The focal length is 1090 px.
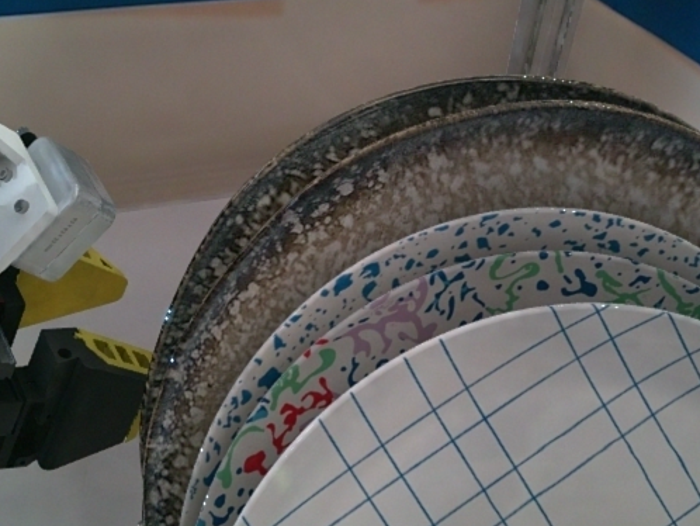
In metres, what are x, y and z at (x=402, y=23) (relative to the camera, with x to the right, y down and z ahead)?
(0.042, -0.192, 0.869)

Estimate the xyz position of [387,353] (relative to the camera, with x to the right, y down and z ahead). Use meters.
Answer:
(0.013, 0.031, 0.370)

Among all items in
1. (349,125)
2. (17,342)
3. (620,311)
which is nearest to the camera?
(620,311)

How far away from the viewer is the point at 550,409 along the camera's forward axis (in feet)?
1.158

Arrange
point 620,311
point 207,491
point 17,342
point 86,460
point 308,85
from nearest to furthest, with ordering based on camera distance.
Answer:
point 620,311
point 207,491
point 86,460
point 17,342
point 308,85

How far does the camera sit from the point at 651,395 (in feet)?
1.179

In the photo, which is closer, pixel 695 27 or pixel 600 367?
pixel 600 367

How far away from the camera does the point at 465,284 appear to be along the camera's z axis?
370 mm

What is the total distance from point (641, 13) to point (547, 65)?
0.096 m

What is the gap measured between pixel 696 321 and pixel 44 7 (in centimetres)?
54.2

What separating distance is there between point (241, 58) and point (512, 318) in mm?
536

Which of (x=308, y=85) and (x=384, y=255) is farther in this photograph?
(x=308, y=85)

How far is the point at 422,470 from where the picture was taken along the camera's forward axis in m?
0.346

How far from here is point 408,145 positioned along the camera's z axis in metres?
0.366

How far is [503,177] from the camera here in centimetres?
38.6

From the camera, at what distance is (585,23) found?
901 millimetres

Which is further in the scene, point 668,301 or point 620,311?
point 668,301

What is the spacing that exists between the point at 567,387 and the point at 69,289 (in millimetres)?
263

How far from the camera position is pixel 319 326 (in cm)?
37.0

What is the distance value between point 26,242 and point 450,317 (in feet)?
0.530

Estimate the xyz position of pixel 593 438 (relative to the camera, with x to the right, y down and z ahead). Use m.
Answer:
(0.080, 0.057, 0.357)

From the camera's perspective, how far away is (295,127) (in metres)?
0.884

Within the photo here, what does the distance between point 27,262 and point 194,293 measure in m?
0.068
